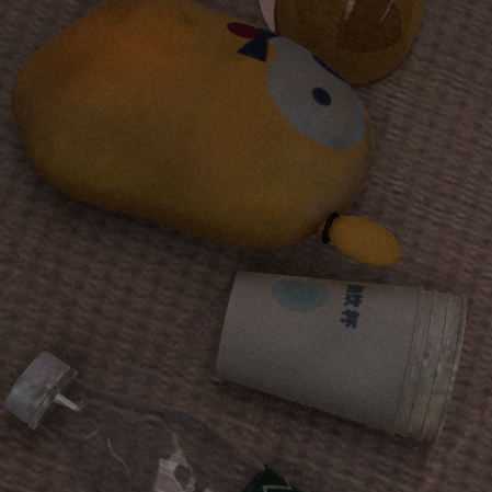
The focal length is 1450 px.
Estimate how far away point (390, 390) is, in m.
0.642
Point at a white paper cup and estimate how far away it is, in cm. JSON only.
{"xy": [366, 330], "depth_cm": 64.3}
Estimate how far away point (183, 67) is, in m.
0.629
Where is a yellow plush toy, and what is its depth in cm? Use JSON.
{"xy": [226, 166], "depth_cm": 61.8}
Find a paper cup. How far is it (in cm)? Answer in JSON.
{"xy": [447, 310], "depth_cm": 65.3}
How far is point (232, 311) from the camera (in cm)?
64.5
